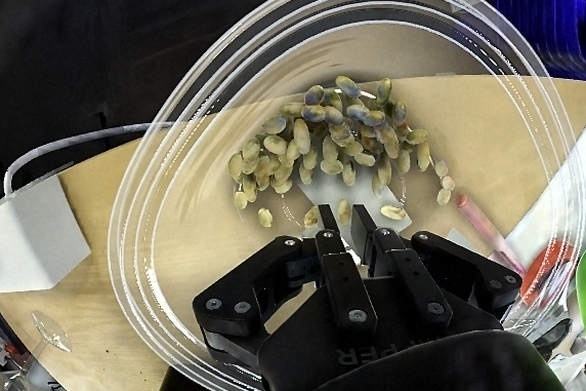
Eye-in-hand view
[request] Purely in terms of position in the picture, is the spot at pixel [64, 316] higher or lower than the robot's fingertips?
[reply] Lower
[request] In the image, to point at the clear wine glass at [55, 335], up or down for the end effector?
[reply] Down
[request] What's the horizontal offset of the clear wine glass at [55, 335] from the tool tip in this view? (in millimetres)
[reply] Left by 357 millimetres
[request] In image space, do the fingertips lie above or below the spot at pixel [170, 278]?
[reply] Above
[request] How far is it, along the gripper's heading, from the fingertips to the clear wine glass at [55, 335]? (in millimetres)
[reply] 11 millimetres
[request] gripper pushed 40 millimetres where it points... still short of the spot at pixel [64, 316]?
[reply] No
